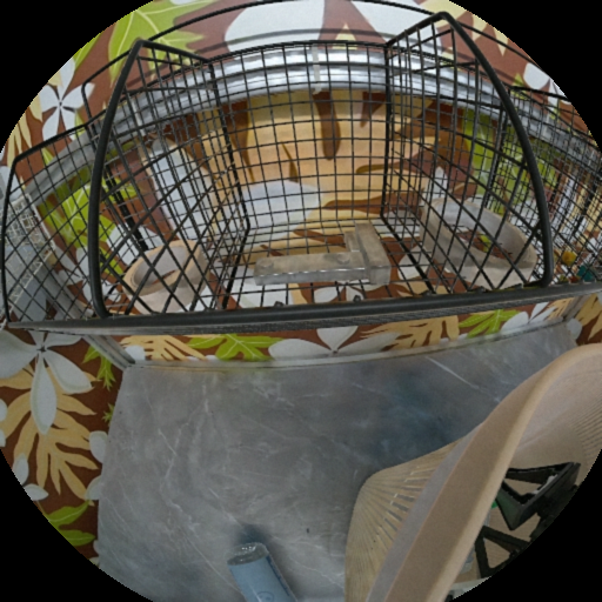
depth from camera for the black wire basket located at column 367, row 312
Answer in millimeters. 37 mm.
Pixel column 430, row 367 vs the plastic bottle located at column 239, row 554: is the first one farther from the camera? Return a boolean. True
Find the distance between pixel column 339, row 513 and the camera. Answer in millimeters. 214 mm.
